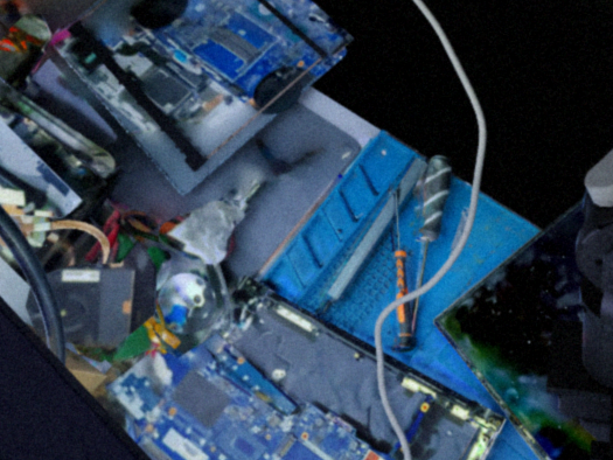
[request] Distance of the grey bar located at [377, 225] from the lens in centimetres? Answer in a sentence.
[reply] The grey bar located at [377, 225] sits 89.5 cm from the camera.
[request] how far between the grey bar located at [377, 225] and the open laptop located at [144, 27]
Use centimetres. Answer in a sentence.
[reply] The direct distance between the grey bar located at [377, 225] and the open laptop located at [144, 27] works out to 43.8 cm.
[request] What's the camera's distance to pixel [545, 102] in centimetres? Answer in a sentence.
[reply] Along the camera's viewing axis, pixel [545, 102] is 172.5 cm out.
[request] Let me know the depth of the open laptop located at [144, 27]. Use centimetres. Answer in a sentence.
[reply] The range from the camera to the open laptop located at [144, 27] is 109.5 cm.
